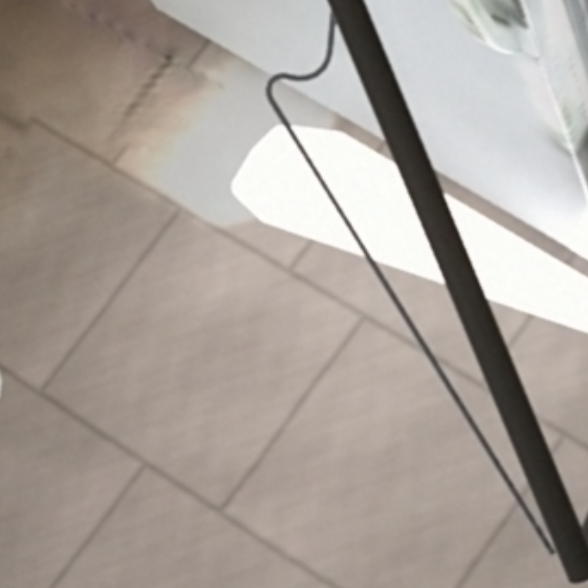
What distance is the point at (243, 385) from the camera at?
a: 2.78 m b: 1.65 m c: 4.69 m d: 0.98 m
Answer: a
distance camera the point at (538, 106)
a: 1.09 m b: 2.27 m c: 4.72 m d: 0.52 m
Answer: b
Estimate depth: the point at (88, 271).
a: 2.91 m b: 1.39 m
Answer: a
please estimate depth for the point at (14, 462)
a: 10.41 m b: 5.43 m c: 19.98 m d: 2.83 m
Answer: d
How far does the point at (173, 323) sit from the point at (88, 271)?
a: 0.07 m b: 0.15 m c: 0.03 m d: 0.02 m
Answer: b
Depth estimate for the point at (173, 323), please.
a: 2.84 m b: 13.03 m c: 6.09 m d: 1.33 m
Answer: a
